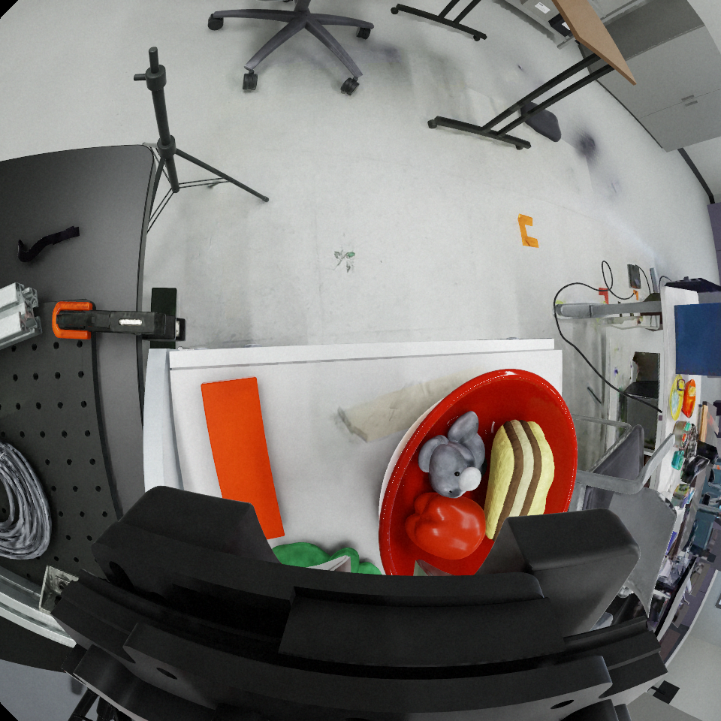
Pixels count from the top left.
the red toy vegetable seen at [458, 523] from gripper fingertips	72 mm
left-right and up-down from the gripper axis to the point at [474, 422]	54 mm right / 27 mm up
the orange red block seen at [247, 464] offset from the fingertips along pointing direction	34 mm
